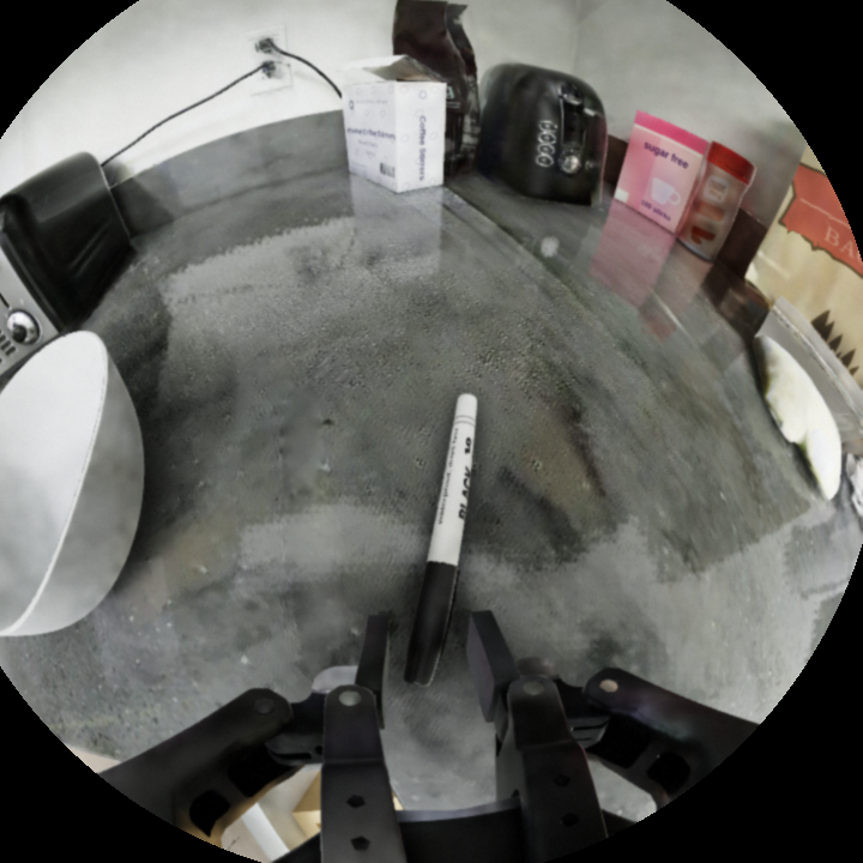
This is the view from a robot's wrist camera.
the black toaster located at (x=537, y=154) relative to the jaws, all three axes please
[cm] No need to be exact. Number only. Positive means right and down and forward. -> (+15, -38, +18)
How far does the white bowl located at (x=49, y=501) sit from the gripper fingertips? [cm] No need to be exact. Number only. -> 25
Up or down from the gripper's aim in the wrist cam: how far to the spot at (x=313, y=459)? [cm] No need to be exact. Number only. Count down as positive. -> -6
Follow the gripper's pointing line: does it get within 2.4 cm of the spot at (x=299, y=587)? -> nope
